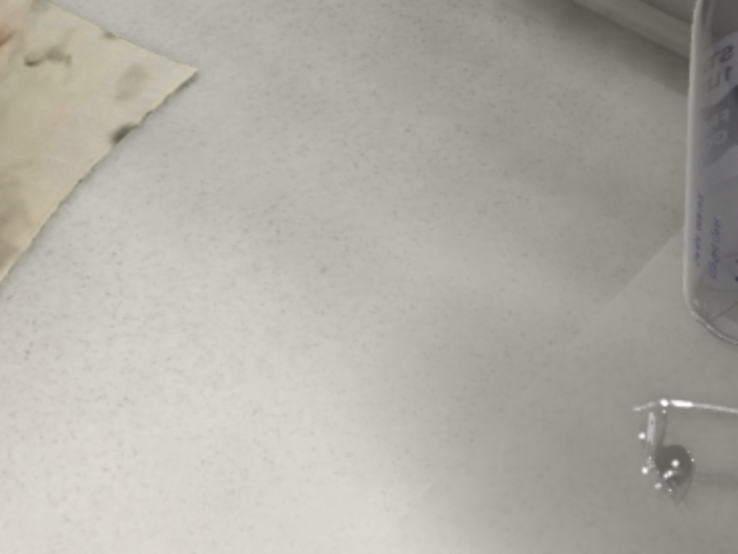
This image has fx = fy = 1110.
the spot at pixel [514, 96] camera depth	759 millimeters
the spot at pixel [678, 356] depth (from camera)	626 millimeters
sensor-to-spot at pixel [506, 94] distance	762 millimeters
